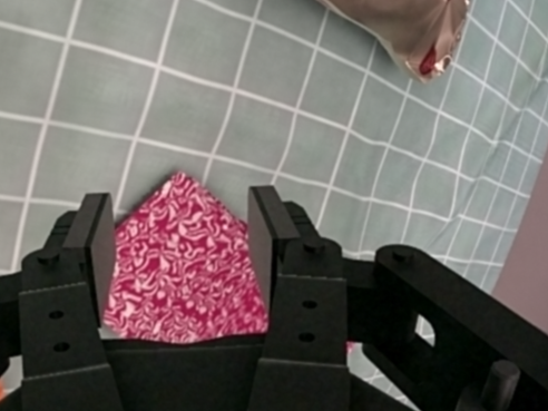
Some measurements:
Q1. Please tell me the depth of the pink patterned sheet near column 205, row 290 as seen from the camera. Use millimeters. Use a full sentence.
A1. Measured from the camera, the pink patterned sheet near column 205, row 290 is 323 millimeters away.

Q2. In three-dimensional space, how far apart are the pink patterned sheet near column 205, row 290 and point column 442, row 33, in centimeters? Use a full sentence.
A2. In the real scene, the pink patterned sheet near column 205, row 290 and point column 442, row 33 are separated by 21.2 centimeters, point to point.

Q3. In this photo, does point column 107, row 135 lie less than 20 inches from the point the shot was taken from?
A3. Yep.

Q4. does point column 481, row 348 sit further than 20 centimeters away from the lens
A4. Nope.

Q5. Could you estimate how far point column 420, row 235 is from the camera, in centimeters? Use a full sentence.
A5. In camera coordinates, point column 420, row 235 has a depth of 44.2 centimeters.

